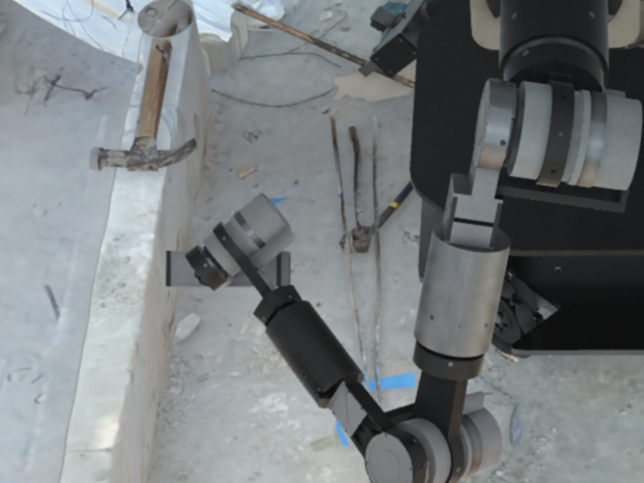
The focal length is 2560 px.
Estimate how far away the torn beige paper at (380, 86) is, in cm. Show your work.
Actual span ≈ 10.5 cm
Endpoints: (338, 86), (408, 86)
Span in pixels = 408 - 338 = 70 px
Distance from the camera = focal length · actual span / span in pixels = 2560 · 10.5 / 70 = 384.0 cm
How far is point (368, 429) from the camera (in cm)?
284.7
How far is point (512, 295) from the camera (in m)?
3.303
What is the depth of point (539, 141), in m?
2.666
